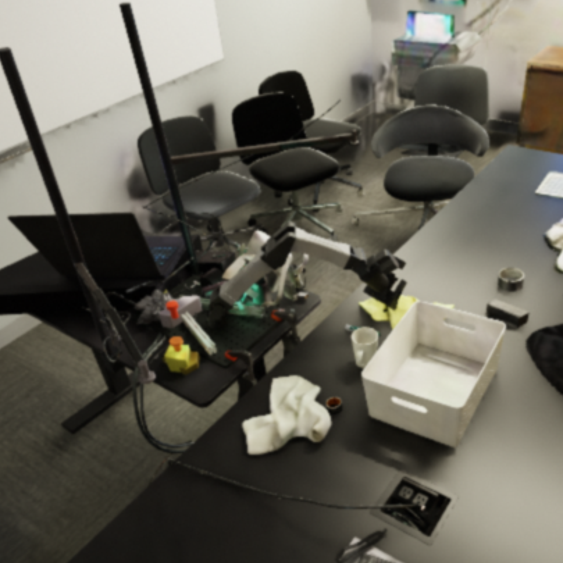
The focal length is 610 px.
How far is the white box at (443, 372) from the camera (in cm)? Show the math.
True span ≈ 31.8 cm
Endpoints: (379, 348), (486, 388)
Span in pixels = √((486 - 379)² + (388 - 348)²) = 114 px
Depth = focal length · true span / span in pixels = 610 · 31.8 / 114 = 170.2 cm
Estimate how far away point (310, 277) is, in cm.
360.3
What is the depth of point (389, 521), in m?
1.458
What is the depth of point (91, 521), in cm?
237.7
